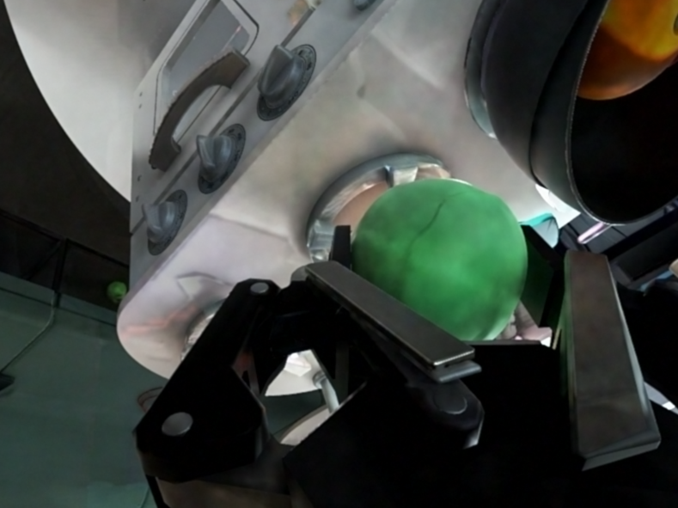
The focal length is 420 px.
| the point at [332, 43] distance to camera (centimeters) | 27.3 |
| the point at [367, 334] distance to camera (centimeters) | 9.0 |
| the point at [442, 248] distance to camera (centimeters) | 12.8 |
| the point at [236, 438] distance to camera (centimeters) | 7.2 |
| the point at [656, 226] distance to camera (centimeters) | 147.9 |
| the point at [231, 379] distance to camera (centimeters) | 8.4 |
